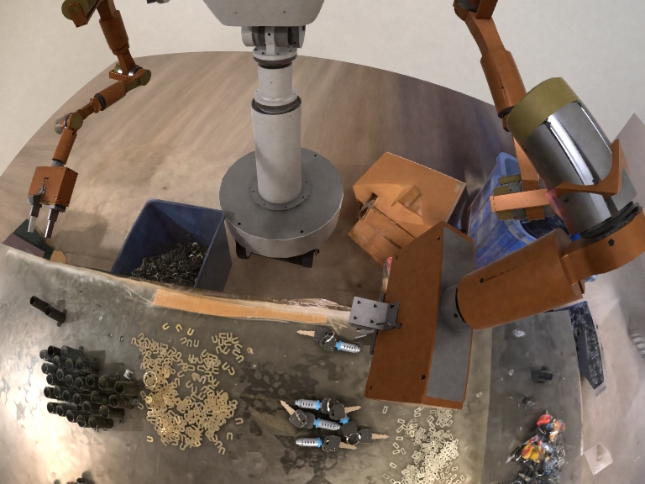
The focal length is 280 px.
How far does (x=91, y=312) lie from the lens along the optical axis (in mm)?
391

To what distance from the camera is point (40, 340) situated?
33.7 cm

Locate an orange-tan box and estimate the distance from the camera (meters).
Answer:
(388,230), 1.288 meters

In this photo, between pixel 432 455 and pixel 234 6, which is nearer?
pixel 432 455

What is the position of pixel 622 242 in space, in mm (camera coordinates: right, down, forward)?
(135, 0, 73)

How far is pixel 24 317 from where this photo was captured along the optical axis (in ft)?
1.15

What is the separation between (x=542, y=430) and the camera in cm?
31.8

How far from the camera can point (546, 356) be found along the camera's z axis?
41.5cm

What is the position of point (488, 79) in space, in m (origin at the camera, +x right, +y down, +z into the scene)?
(0.290, -0.284, 0.369)

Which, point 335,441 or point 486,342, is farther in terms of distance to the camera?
point 486,342

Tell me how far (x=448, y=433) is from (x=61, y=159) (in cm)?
97.1

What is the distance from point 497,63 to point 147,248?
134.3cm

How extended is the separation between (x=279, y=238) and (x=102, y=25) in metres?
0.95

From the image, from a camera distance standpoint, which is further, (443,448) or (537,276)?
(443,448)

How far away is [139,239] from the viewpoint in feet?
3.33

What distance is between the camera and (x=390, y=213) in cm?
134.1

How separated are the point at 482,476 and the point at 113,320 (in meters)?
0.71

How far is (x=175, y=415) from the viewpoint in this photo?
0.33 meters
